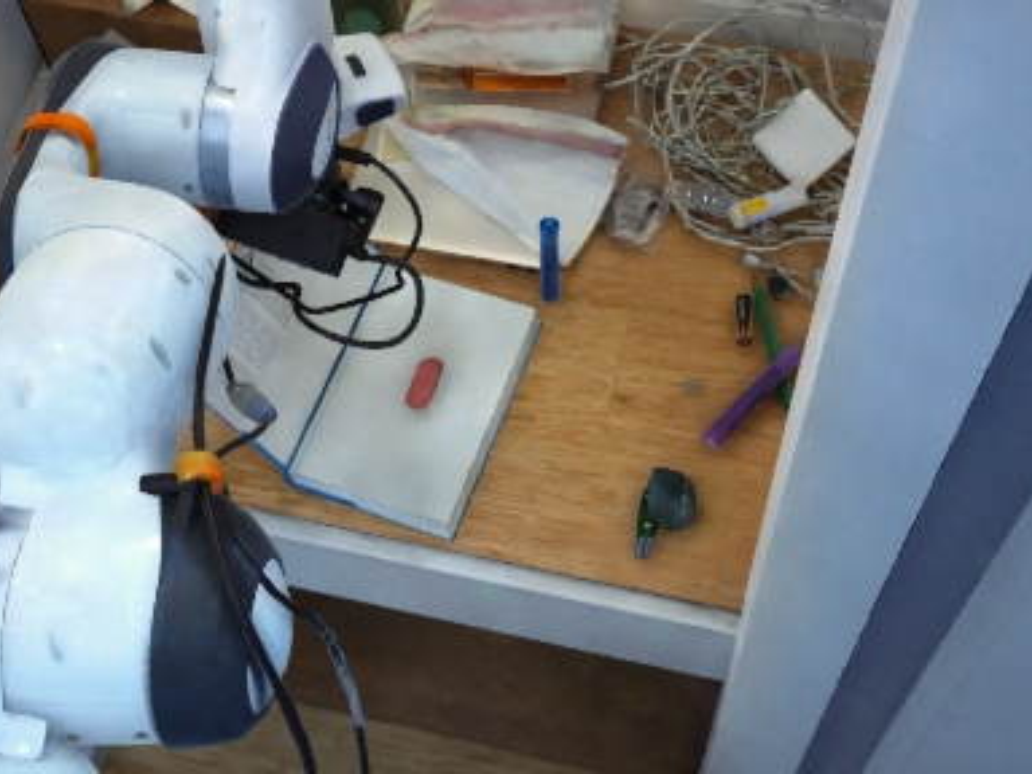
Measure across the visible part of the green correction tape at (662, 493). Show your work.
True size: about 4.4 cm
Edges: (640, 510), (690, 522)
Size in pixels = sqrt((690 - 640)^2 + (522 - 510)^2) = 51 px
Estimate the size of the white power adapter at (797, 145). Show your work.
True size: about 7.0 cm
Edges: (776, 166), (832, 114)
Size in pixels = sqrt((832 - 776)^2 + (166 - 114)^2) = 76 px
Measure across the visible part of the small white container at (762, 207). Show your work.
True size: about 6.1 cm
Edges: (731, 219), (792, 196)
Size in pixels = sqrt((792 - 731)^2 + (219 - 196)^2) = 65 px
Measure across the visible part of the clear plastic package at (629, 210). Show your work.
True size: about 5.6 cm
Edges: (607, 199), (659, 225)
Size in pixels = sqrt((659 - 607)^2 + (225 - 199)^2) = 58 px
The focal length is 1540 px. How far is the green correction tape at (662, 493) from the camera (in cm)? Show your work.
Distance = focal length * true size / size in pixels = 1540 * 4.4 / 51 = 132.9 cm
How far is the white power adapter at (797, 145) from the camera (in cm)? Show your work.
Distance = focal length * true size / size in pixels = 1540 * 7.0 / 76 = 141.8 cm
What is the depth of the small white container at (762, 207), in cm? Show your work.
Distance = focal length * true size / size in pixels = 1540 * 6.1 / 65 = 144.5 cm
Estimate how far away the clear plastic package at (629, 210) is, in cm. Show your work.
Distance = focal length * true size / size in pixels = 1540 * 5.6 / 58 = 148.7 cm
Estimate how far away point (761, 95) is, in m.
1.491
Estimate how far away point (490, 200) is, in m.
1.481
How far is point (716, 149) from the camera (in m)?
1.513
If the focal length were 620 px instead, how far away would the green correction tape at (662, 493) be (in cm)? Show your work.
Distance = focal length * true size / size in pixels = 620 * 4.4 / 51 = 53.5 cm
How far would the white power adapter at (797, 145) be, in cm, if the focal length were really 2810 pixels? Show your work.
Distance = focal length * true size / size in pixels = 2810 * 7.0 / 76 = 258.8 cm
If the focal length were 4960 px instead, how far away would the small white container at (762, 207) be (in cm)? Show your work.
Distance = focal length * true size / size in pixels = 4960 * 6.1 / 65 = 465.5 cm
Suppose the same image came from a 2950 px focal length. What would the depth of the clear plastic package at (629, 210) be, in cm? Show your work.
Distance = focal length * true size / size in pixels = 2950 * 5.6 / 58 = 284.8 cm
